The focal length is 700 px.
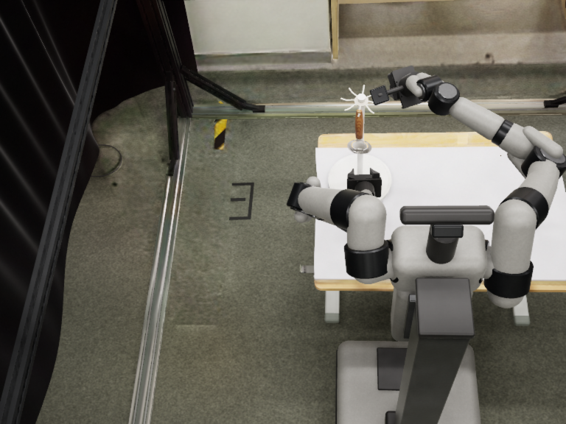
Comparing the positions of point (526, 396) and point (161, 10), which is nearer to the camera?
point (526, 396)

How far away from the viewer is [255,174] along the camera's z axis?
3.11 m

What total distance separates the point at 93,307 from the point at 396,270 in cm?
171.5

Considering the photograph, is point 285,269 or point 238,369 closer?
point 238,369

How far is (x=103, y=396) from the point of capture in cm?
263.2

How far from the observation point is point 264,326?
2725mm

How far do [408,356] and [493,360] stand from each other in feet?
3.45

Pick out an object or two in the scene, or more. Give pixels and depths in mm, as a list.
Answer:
- egg separator (360, 134): 2020 mm

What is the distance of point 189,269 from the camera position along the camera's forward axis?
288.8cm

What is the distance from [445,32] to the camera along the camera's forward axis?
3.47 m

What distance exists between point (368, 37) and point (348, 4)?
0.26 metres

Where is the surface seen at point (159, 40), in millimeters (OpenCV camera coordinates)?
(-509, -710, 2871)

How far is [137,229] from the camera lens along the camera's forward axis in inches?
118.62

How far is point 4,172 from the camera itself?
2423mm

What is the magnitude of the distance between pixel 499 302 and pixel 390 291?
49.89 inches

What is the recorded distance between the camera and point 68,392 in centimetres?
265.2

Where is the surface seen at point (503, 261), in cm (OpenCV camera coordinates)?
(45.5, 10.3, 143.6)

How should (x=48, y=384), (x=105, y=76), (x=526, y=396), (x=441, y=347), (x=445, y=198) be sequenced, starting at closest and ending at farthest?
(x=441, y=347) < (x=445, y=198) < (x=526, y=396) < (x=48, y=384) < (x=105, y=76)
